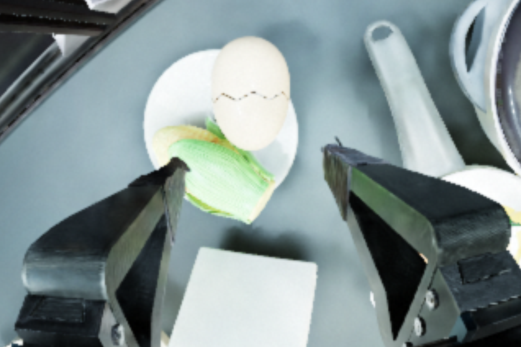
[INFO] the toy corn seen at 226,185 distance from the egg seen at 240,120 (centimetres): 3.8
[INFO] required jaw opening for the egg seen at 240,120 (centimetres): 3.5
